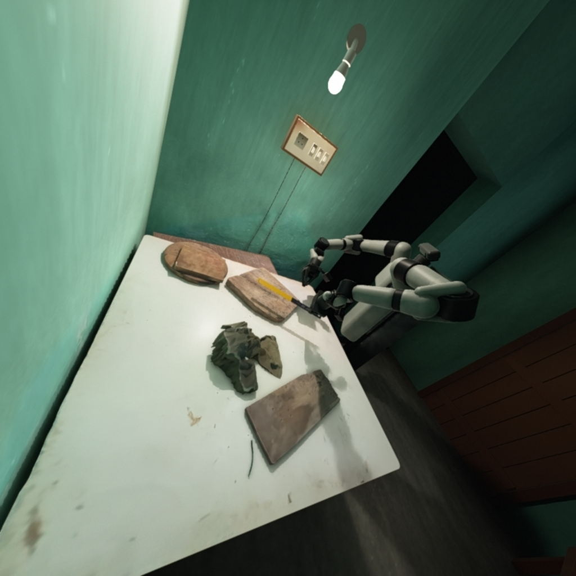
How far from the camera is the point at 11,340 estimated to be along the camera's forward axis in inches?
9.35

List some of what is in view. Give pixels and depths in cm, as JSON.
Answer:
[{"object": "grey brown wooden plank", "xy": [273, 416], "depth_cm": 59.0}, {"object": "olive green cloth", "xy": [230, 354], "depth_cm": 60.1}, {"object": "rectangular wooden block", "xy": [205, 264], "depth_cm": 87.4}]

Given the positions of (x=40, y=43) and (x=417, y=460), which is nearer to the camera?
(x=40, y=43)

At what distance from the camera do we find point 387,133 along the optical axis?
3.391 feet

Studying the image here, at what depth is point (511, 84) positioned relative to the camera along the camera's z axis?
3.343 feet

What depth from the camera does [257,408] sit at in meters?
0.582

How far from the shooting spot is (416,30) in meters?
0.805

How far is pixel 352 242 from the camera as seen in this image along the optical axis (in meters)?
1.205

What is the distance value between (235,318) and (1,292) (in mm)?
616

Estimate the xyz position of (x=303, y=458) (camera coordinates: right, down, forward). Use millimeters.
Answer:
(43, 470, 566)

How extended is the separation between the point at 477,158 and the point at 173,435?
2.074 meters

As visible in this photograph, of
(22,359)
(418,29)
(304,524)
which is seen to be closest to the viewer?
(22,359)

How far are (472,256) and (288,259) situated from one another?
72.16 inches

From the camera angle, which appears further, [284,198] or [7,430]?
[284,198]

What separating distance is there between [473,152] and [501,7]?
633 mm

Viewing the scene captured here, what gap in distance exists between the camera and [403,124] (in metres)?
1.022

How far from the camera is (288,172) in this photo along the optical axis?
104.2cm

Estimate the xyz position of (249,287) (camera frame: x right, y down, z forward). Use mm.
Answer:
(-176, -4, 935)
